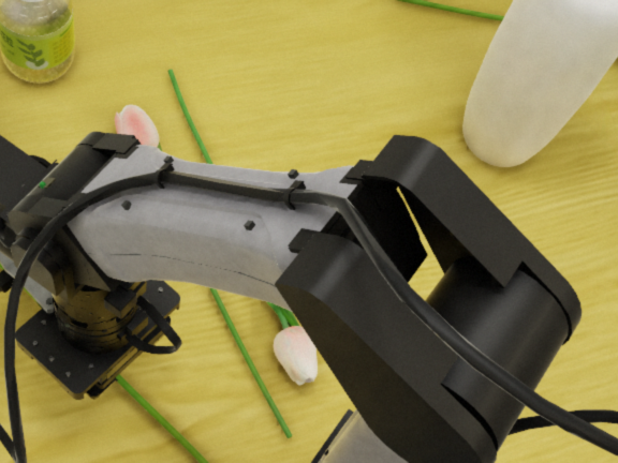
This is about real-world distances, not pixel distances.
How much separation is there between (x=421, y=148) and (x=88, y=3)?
2.081ft

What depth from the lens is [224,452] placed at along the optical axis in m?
0.829

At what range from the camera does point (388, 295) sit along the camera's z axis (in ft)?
1.383

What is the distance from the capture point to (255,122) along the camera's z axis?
38.27 inches

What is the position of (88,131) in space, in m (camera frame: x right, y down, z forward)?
(-0.194, -0.088, 0.938)

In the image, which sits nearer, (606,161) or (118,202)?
(118,202)

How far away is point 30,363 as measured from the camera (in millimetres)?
835

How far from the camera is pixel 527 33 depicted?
0.836m

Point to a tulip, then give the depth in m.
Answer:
(185, 441), 0.819 m

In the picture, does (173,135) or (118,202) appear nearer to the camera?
(118,202)

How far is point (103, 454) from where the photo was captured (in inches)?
32.00

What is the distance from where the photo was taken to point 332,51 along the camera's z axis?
40.29 inches

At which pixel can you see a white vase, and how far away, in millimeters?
(536,62), 845 millimeters

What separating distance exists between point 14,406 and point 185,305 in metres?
0.323

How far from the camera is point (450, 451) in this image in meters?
0.441

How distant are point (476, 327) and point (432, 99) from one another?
1.967 feet

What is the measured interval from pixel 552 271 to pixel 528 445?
1.476ft

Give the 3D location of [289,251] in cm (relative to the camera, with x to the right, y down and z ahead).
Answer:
(-0.8, 0.8, 44.0)

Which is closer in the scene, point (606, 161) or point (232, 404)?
point (232, 404)

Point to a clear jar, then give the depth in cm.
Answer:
(47, 33), 88.8 cm
